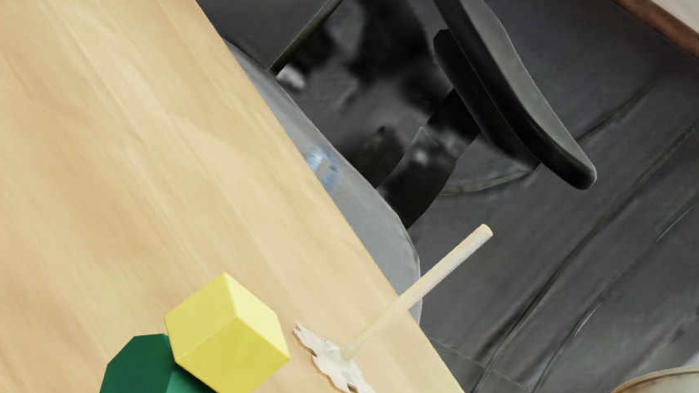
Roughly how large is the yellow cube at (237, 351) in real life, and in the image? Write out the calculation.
Physical span ≈ 4.3 cm
Edges: (191, 296), (263, 382)
Span in pixels = √((263 - 191)² + (382 - 296)²) = 112 px
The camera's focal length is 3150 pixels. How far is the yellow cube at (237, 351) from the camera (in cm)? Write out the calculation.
Distance = focal length × physical span / span in pixels = 3150 × 4.3 / 112 = 120.9 cm
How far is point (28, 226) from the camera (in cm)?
134.4
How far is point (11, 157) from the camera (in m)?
1.397
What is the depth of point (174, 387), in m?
1.135
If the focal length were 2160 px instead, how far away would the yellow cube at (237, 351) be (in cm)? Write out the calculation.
Distance = focal length × physical span / span in pixels = 2160 × 4.3 / 112 = 82.9 cm
